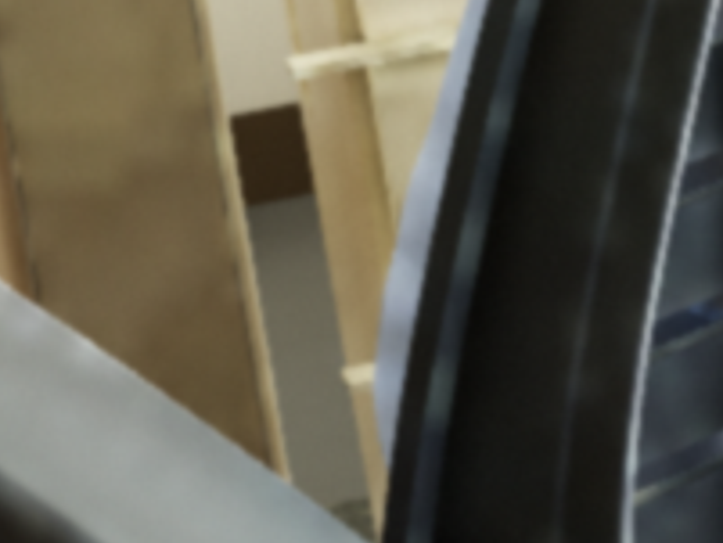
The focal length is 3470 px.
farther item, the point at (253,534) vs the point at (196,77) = the point at (196,77)
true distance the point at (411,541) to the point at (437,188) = 8cm
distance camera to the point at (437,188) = 58cm
